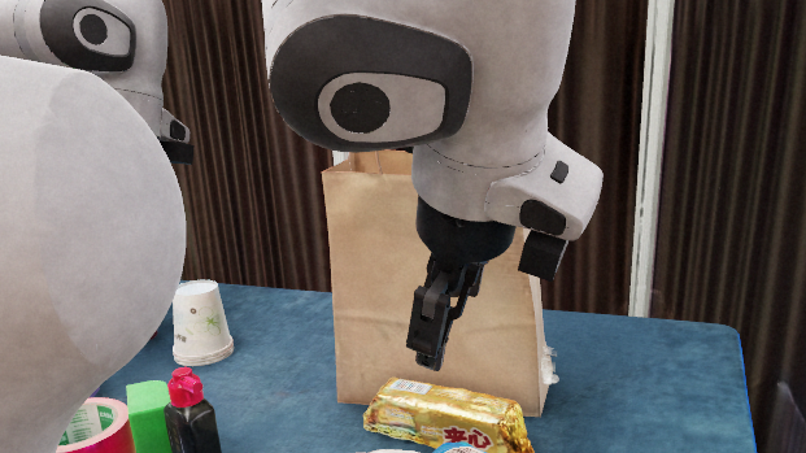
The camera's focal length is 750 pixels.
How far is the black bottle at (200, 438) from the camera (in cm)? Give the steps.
True span ≈ 4.9 cm
Opposite edges: (170, 444), (219, 435)
Apparent span = sqrt((219 - 170)^2 + (444 - 435)^2) = 50 px
Depth = focal length * true span / apparent span = 750 * 4.9 / 50 = 73.5 cm
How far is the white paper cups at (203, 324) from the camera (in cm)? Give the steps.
True span ≈ 10.7 cm
Opposite edges: (203, 280), (203, 364)
Apparent span = 364 - 280 = 84 px
Depth = focal length * true span / apparent span = 750 * 10.7 / 84 = 95.5 cm
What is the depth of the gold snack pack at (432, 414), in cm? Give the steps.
True span ≈ 15.9 cm
Opposite edges: (371, 401), (526, 435)
Apparent span = sqrt((526 - 371)^2 + (435 - 401)^2) = 159 px
Depth = focal length * true span / apparent span = 750 * 15.9 / 159 = 75.0 cm
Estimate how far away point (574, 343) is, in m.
0.949
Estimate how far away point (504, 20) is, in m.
0.397
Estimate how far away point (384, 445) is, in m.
0.744
